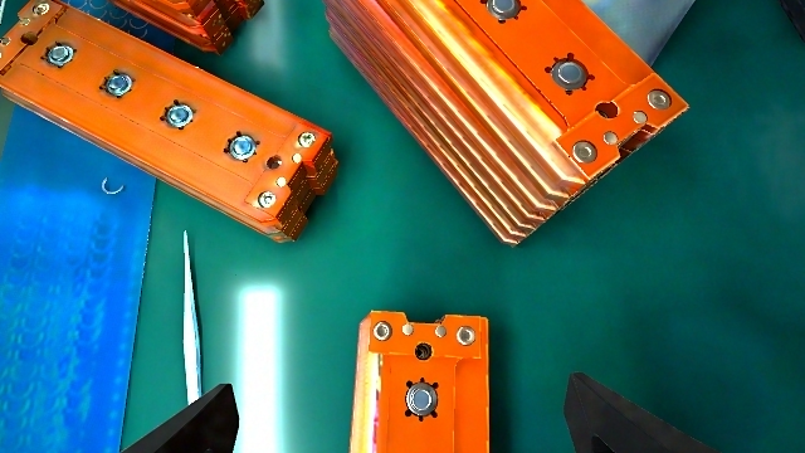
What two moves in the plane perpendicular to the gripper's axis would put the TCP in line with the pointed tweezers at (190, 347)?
11.2 cm left; 6.3 cm down
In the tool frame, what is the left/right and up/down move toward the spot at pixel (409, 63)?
0.7 cm right; 8.0 cm up
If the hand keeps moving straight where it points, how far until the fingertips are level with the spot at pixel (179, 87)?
15.4 cm
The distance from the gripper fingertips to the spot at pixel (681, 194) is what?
24.1 cm
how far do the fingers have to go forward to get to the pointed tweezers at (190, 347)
10.0 cm
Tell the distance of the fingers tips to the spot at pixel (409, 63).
15.3 cm
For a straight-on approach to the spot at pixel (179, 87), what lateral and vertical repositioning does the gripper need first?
11.7 cm left; 6.8 cm up
